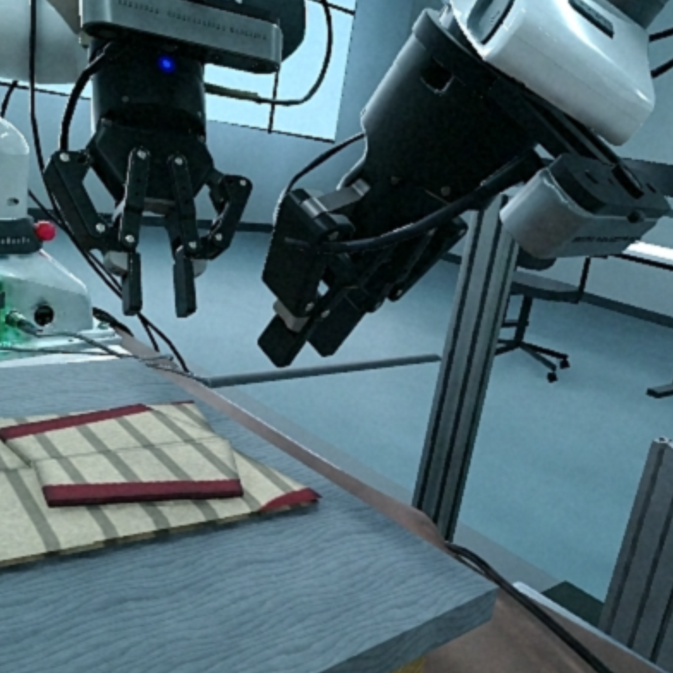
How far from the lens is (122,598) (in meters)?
0.324

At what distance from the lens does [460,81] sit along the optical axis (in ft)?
1.031

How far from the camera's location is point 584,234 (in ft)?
0.948

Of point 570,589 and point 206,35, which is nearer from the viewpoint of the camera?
point 206,35

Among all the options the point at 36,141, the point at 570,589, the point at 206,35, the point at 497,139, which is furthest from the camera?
the point at 570,589

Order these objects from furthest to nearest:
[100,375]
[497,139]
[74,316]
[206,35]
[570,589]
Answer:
[570,589], [74,316], [100,375], [206,35], [497,139]

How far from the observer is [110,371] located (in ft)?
1.955

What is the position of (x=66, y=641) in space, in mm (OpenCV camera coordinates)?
(-103, 117, 293)

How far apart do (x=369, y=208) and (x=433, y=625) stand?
19.1 centimetres

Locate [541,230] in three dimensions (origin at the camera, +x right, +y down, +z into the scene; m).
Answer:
(0.074, -0.038, 0.276)

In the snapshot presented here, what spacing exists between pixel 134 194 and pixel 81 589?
10.32 inches

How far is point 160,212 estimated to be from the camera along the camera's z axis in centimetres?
52.7

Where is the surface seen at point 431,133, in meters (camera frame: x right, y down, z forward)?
(0.040, -0.085, 0.325)

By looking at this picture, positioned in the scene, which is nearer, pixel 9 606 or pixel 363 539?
pixel 9 606

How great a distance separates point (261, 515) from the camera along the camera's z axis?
0.412m

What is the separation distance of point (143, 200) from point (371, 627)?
30.6 cm

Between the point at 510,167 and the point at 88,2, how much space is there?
0.880ft

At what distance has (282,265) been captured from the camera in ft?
1.158

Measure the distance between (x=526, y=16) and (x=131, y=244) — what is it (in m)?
0.312

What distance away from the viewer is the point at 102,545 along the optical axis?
13.99 inches

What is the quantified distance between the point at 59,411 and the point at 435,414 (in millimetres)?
903

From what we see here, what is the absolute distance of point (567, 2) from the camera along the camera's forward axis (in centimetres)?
27.0

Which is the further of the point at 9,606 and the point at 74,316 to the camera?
the point at 74,316
